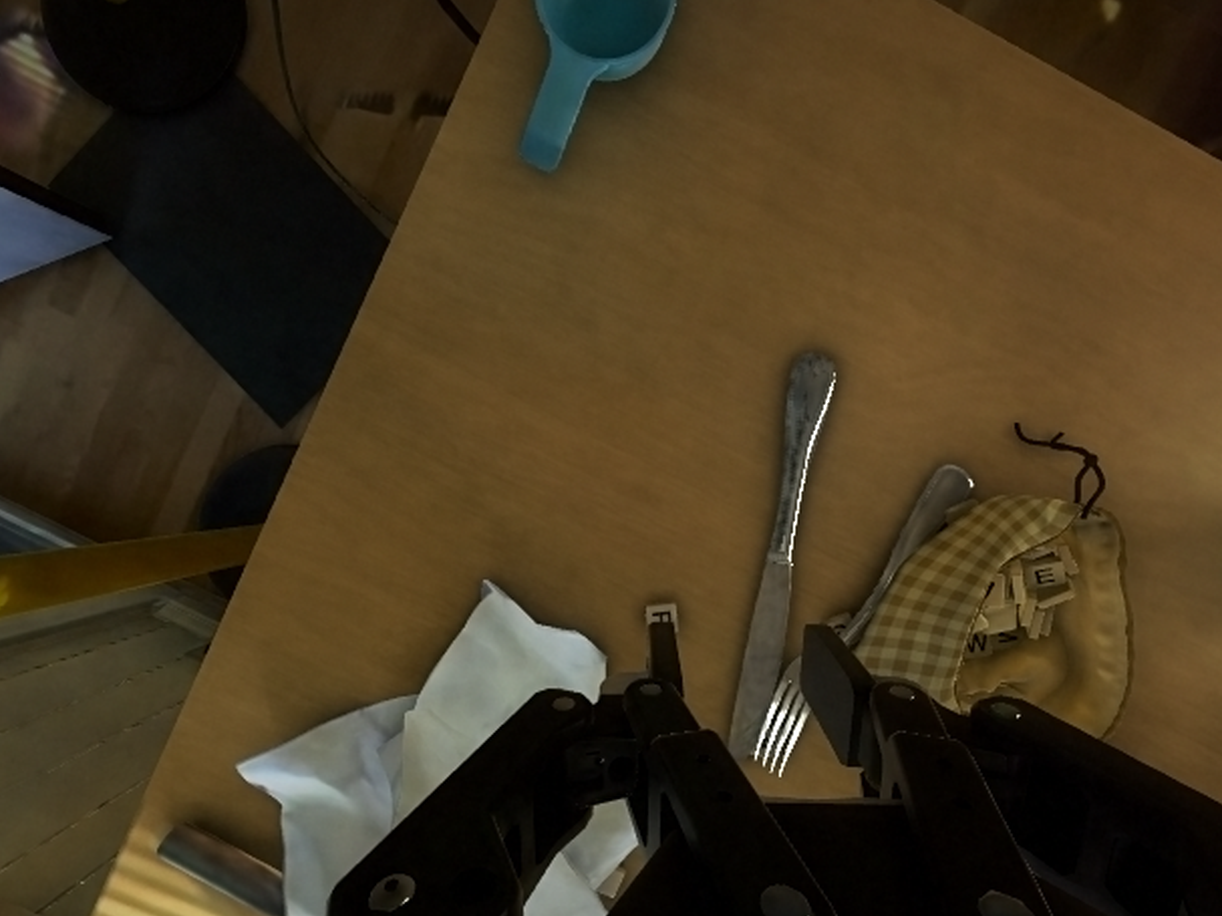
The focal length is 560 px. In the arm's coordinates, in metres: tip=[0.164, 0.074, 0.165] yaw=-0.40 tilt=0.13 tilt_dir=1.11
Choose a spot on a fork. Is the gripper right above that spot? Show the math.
Fork: pixel (945, 480)
Where the gripper would land: (681, 558)
Gap right in the image: about 0.154 m
Gap up in the image: about 0.050 m
Image right, in the arm's axes = (cos(yaw), sin(yaw)) = (cos(-0.40), sin(-0.40)) = (0.921, -0.389)
Image up, in the arm's axes = (-sin(yaw), cos(yaw)) = (0.389, 0.921)
Move = gap right * image right + gap up * image up = 0.154 * (0.921, -0.389) + 0.050 * (0.389, 0.921) = (0.161, -0.014) m
New position = tip + move = (0.164, 0.074) + (0.161, -0.014) = (0.325, 0.060) m
Length of the move = sqrt(0.161^2 + (-0.014)^2) = 0.162 m
Lined up (within 0.02 m)? 0.162 >= 0.02, so no
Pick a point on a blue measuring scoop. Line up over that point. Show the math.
Blue measuring scoop: pixel (606, 13)
Where the gripper would land: (681, 558)
Gap right in the image: about -0.049 m
Gap up in the image: about 0.304 m
Image right, in the arm's axes = (cos(yaw), sin(yaw)) = (cos(-0.40), sin(-0.40)) = (0.921, -0.389)
Image up, in the arm's axes = (-sin(yaw), cos(yaw)) = (0.389, 0.921)
Move = gap right * image right + gap up * image up = -0.049 * (0.921, -0.389) + 0.304 * (0.389, 0.921) = (0.073, 0.299) m
New position = tip + move = (0.164, 0.074) + (0.073, 0.299) = (0.237, 0.373) m
Length of the move = sqrt(0.073^2 + 0.299^2) = 0.308 m
Lined up before the move (within 0.02 m)? 0.308 >= 0.02, so no
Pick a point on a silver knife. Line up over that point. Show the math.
Silver knife: pixel (808, 387)
Where the gripper would land: (681, 558)
Gap right in the image: about 0.070 m
Gap up in the image: about 0.101 m
Image right, in the arm's axes = (cos(yaw), sin(yaw)) = (cos(-0.40), sin(-0.40)) = (0.921, -0.389)
Image up, in the arm's axes = (-sin(yaw), cos(yaw)) = (0.389, 0.921)
Move = gap right * image right + gap up * image up = 0.070 * (0.921, -0.389) + 0.101 * (0.389, 0.921) = (0.104, 0.066) m
New position = tip + move = (0.164, 0.074) + (0.104, 0.066) = (0.268, 0.140) m
Length of the move = sqrt(0.104^2 + 0.066^2) = 0.123 m
Lined up before the move (within 0.02 m)? 0.123 >= 0.02, so no
